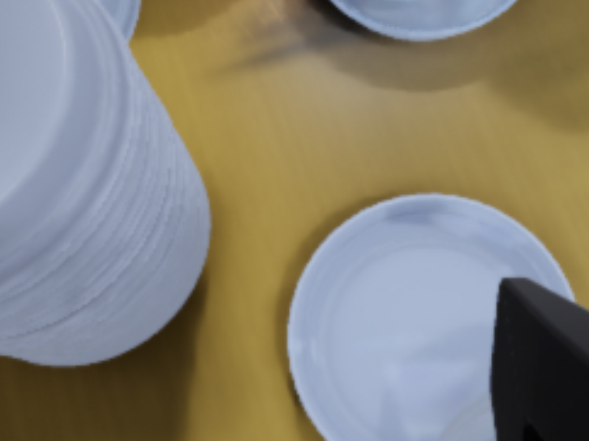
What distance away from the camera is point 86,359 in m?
0.24

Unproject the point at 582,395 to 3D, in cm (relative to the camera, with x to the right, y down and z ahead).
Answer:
(1.9, 1.2, 5.1)

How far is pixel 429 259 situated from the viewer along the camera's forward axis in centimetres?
24.4

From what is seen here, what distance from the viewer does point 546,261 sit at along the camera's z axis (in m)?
0.23

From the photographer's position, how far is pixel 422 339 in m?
0.24

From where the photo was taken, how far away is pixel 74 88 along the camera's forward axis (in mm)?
149

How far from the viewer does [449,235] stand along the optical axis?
0.807 ft

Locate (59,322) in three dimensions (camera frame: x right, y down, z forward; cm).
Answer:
(-5.5, 2.4, 19.0)

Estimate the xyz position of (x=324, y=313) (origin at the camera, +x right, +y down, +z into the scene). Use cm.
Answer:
(1.0, 2.9, 24.3)

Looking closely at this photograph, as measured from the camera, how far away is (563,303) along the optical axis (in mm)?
64

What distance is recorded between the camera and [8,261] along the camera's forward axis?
15.1cm

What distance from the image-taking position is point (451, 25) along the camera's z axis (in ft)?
0.88
